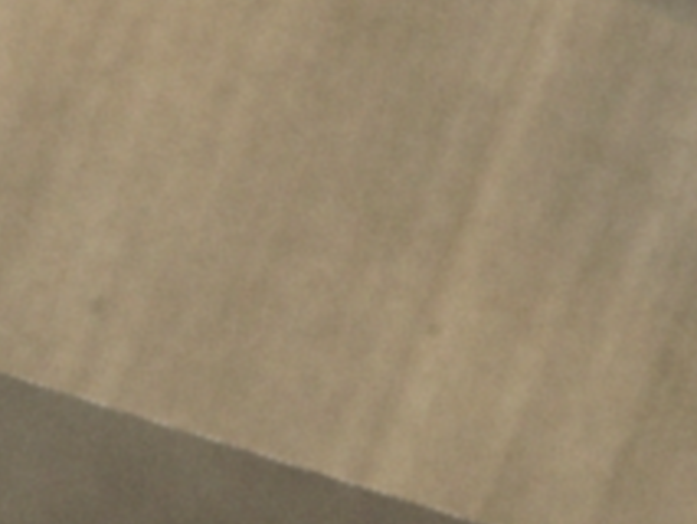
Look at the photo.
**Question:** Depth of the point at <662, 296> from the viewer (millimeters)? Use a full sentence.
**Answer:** From the viewpoint of this photo, the point at <662, 296> is 374 millimetres away.

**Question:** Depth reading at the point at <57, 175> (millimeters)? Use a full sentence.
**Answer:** The depth at the point at <57, 175> is 343 millimetres.

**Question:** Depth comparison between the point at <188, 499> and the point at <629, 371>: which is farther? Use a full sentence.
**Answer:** Of the point at <188, 499> and the point at <629, 371>, the one farther from the camera is the point at <188, 499>.

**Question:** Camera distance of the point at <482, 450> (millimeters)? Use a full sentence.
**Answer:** Judging by eye, the point at <482, 450> is 372 millimetres from the camera.

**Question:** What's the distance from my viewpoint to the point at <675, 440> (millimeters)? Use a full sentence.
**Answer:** Measured from the camera, the point at <675, 440> is 381 millimetres away.

